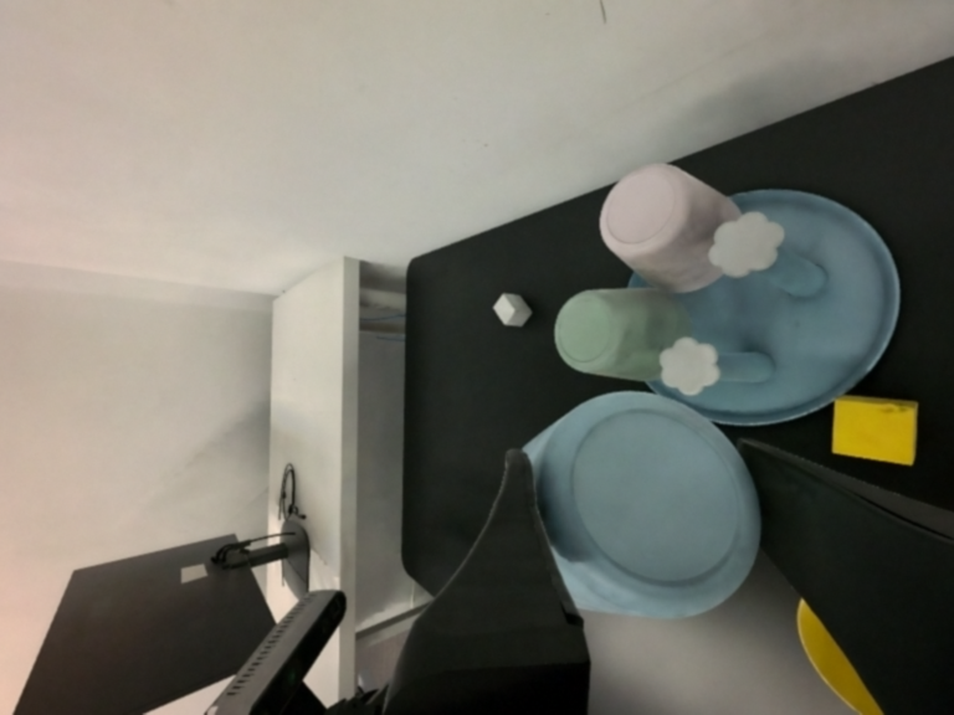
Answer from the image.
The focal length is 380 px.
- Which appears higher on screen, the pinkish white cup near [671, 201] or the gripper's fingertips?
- the pinkish white cup near [671, 201]
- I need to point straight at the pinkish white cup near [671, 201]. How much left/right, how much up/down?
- 2.6 in right, 3.4 in up
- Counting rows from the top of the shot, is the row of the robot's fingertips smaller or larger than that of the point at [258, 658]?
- smaller
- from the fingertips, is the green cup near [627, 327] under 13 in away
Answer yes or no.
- yes
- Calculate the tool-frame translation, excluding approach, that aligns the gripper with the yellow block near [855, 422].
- 7.3 in right, 1.6 in down
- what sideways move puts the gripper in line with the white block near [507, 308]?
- 0.4 in left
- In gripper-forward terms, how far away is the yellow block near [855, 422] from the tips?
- ~4.5 in
